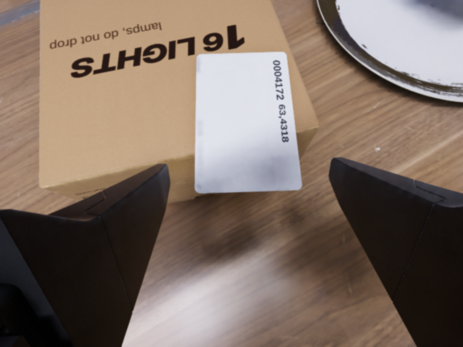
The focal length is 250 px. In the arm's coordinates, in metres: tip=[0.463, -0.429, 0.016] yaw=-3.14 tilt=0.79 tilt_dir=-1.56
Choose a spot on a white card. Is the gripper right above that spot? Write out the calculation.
White card: pixel (258, 115)
Spot straight below the gripper: (248, 180)
Offset right in the picture ~ 0.008 m
Offset up in the picture ~ 0.036 m
Picture right, in the arm's axes = (cos(yaw), sin(yaw)) = (cos(-3.14), sin(-3.14)) = (-1.000, -0.002)
Picture up, in the arm's axes = (-sin(yaw), cos(yaw)) = (0.002, -1.000)
Move = offset right * picture right + offset up * picture up = 0.008 * (-1.000, -0.002) + 0.036 * (0.002, -1.000) = (-0.008, -0.036) m
Target = tip + move = (0.463, -0.429) + (-0.008, -0.036) = (0.455, -0.465) m
Distance to move = sqrt((-0.008)**2 + (-0.036)**2) = 0.037 m
Lined up (within 0.02 m)? 0.037 >= 0.02, so no
